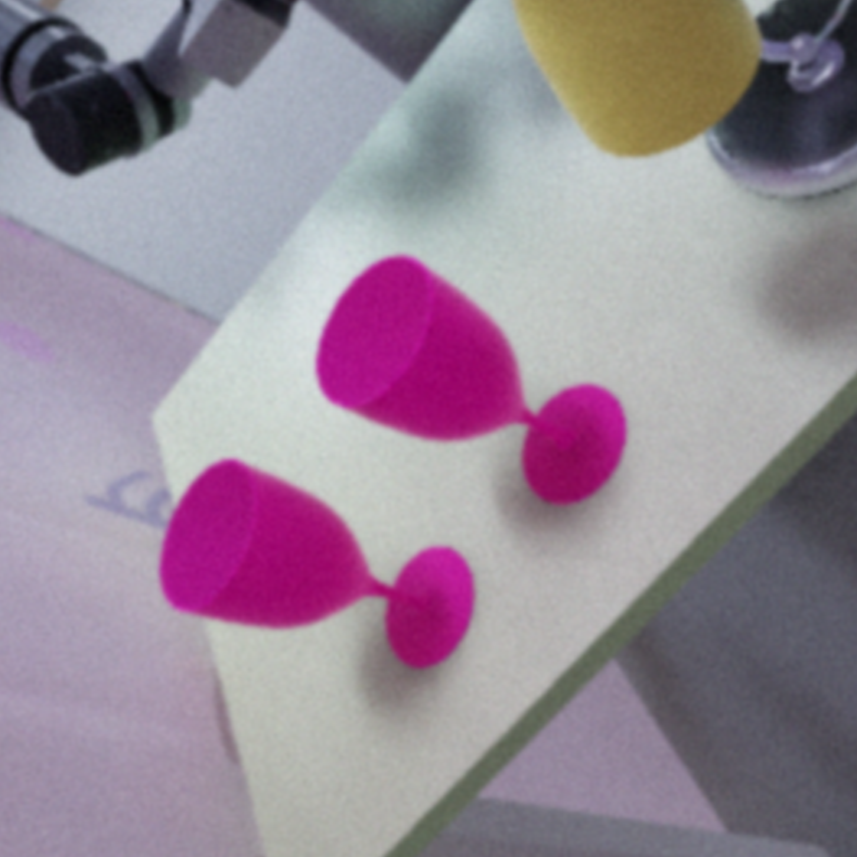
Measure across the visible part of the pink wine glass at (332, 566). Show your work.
True span: about 18.4 cm
Opposite edges: (169, 525), (475, 602)
Span in pixels = sqrt((475 - 169)^2 + (602 - 525)^2) = 316 px
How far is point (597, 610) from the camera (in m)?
0.515
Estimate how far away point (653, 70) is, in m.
0.354
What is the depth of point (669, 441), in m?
0.526
